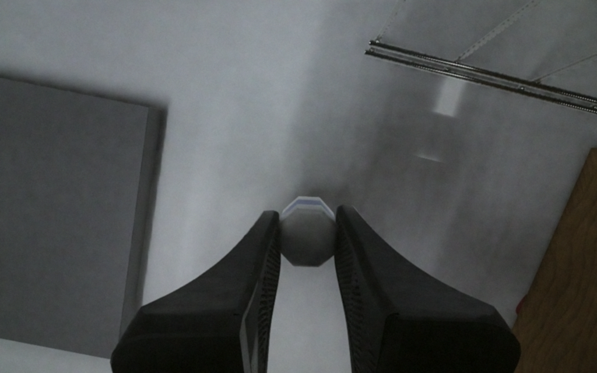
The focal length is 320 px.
- range to the silver wire rack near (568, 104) from gripper tips: 0.140 m.
